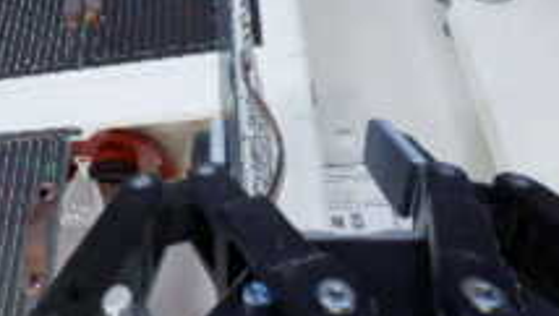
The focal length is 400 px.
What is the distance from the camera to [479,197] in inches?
5.07

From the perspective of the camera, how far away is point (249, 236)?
0.291 ft

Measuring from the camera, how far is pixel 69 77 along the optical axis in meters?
0.38

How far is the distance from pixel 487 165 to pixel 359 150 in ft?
0.72

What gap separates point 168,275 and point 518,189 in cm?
55.1

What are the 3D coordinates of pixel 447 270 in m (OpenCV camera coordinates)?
(0.030, 0.019, 0.084)

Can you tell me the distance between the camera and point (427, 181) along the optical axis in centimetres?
12.4

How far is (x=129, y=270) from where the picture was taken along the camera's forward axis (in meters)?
0.09

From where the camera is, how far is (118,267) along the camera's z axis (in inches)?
3.31

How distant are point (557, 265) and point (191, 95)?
0.31 meters

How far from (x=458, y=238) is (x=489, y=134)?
25.97 inches

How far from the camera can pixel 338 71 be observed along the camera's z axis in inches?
33.23

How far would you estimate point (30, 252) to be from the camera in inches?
12.67

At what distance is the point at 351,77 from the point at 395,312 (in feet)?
2.60

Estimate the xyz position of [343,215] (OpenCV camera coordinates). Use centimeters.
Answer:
(10.5, 9.1, 76.9)

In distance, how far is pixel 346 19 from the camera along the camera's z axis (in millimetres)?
877

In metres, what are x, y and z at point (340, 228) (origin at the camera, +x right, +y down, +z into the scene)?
(0.098, 0.113, 0.763)
